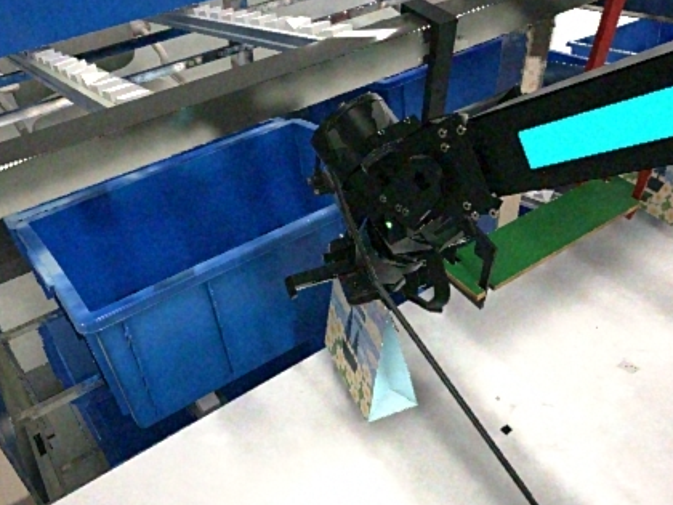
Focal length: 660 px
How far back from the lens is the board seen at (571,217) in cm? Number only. 81.2
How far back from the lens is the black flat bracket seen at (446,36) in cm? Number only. 61.5
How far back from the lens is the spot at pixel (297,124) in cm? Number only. 110.2
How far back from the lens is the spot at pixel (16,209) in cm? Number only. 46.7
